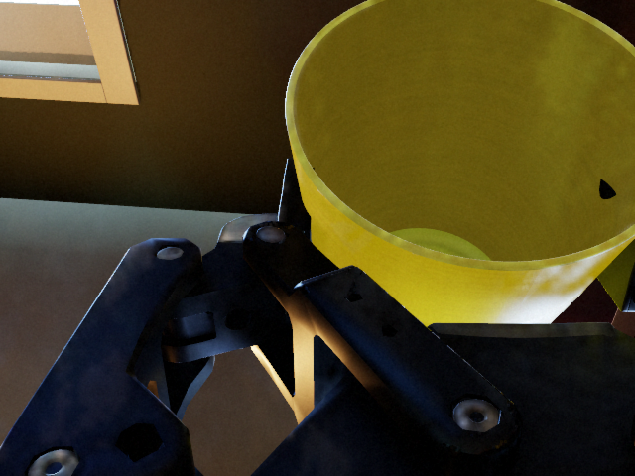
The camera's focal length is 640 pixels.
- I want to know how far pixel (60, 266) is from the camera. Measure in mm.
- About 1967 millimeters.
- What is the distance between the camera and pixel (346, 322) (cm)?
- About 9 centimeters.
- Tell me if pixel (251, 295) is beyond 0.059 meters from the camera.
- Yes.
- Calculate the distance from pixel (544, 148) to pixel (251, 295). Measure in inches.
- About 4 inches.
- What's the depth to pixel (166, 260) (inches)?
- About 4 inches.
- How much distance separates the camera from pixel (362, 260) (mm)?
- About 119 millimeters.
